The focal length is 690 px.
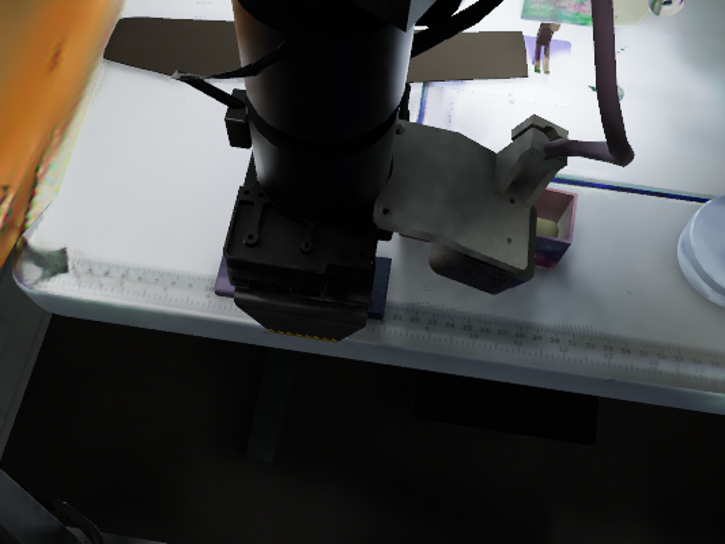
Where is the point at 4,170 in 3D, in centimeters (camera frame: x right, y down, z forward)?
(-21.2, -6.0, 40.5)

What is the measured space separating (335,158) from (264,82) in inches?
1.56

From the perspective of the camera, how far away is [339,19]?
0.612 ft

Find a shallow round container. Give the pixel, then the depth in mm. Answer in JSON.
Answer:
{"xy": [690, 272], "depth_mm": 405}

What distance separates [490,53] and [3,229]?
32.9 centimetres

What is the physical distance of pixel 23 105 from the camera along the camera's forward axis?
42.5 cm

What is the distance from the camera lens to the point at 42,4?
0.465 metres

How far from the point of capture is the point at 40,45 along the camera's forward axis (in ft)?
1.467

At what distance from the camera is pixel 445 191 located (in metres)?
0.286

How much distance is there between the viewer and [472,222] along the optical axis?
0.936 ft

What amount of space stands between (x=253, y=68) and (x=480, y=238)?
133 millimetres

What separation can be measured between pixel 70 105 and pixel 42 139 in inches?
1.27

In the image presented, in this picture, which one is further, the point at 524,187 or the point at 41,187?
the point at 41,187

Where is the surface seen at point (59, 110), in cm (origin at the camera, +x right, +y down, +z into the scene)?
(-19.1, -10.2, 43.1)

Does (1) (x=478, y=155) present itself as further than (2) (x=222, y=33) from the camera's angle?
No

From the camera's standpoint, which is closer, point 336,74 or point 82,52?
point 336,74

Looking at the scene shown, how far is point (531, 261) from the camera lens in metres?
0.305

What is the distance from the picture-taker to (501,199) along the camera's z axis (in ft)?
0.976
